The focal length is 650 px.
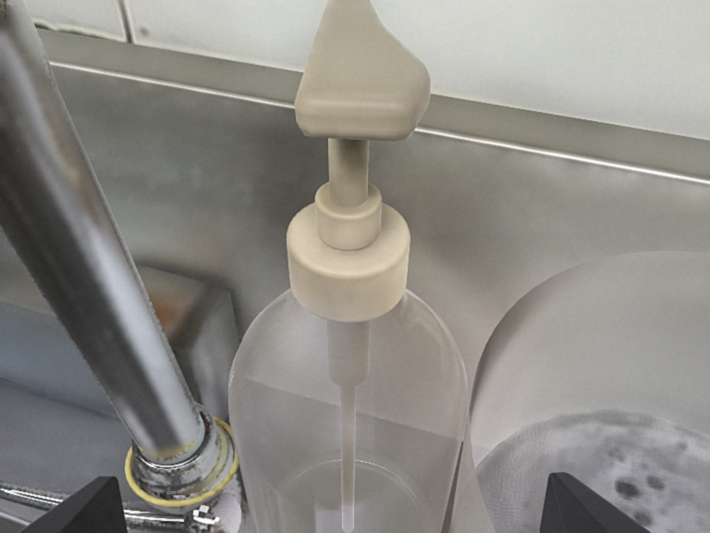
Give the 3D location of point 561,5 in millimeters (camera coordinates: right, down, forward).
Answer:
(62, -78, 194)

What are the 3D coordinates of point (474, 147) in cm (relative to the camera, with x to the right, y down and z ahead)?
(3.8, -3.8, 20.6)

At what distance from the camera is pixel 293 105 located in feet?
0.715

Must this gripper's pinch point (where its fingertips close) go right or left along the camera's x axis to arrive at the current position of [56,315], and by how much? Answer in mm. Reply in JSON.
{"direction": "left", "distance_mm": 68}

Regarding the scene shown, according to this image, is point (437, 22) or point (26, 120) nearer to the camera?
point (26, 120)

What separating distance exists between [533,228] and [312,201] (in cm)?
8.1

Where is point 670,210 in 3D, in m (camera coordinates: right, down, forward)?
(0.097, -0.017, 0.198)

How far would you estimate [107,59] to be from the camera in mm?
240

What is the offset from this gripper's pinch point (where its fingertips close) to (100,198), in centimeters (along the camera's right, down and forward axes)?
(-5.2, -5.3, 3.5)

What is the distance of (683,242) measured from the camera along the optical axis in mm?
205

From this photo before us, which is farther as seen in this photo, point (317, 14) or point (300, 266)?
point (317, 14)

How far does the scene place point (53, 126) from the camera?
120 mm

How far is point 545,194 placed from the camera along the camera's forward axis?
0.209m

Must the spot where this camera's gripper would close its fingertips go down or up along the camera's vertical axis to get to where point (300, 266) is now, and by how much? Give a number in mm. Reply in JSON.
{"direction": "up", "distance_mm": 38}

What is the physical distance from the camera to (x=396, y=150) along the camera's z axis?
0.708 ft

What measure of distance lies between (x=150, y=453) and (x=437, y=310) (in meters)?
0.120

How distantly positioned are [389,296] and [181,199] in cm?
13.5

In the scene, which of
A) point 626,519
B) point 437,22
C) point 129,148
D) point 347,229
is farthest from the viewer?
point 129,148

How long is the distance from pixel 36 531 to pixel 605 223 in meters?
0.182

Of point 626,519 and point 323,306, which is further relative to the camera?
point 323,306

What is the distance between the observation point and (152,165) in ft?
0.843

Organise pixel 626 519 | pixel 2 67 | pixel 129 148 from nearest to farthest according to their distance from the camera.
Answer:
pixel 626 519, pixel 2 67, pixel 129 148

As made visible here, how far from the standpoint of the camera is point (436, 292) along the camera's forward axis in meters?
0.254

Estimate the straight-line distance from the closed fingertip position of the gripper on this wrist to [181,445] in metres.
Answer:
0.118

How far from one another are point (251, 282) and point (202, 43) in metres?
0.101

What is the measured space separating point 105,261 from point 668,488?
0.207 meters

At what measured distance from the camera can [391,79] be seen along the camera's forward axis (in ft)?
0.377
